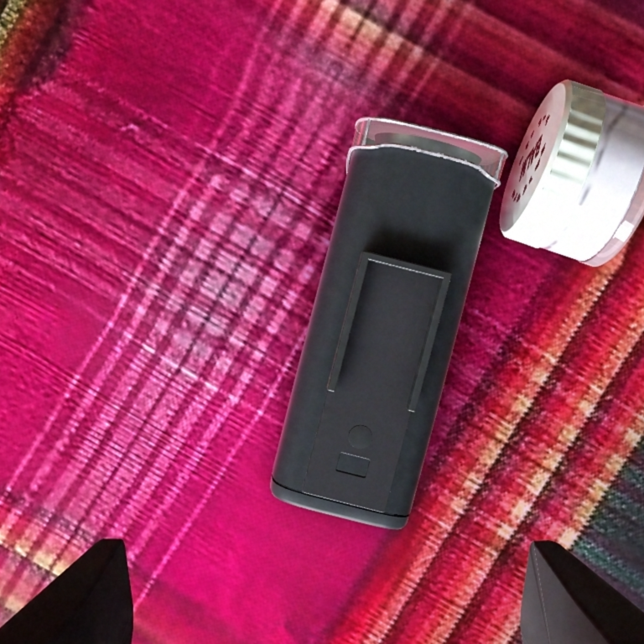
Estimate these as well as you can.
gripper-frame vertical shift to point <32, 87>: Up by 4 centimetres
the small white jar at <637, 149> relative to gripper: Right by 5 centimetres, up by 4 centimetres, forward by 5 centimetres
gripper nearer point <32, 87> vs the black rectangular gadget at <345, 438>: The black rectangular gadget at <345, 438>
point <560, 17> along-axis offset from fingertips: 9 centimetres
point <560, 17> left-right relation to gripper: Right
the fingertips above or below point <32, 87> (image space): Below
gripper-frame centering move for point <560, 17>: Right by 4 centimetres, up by 6 centimetres
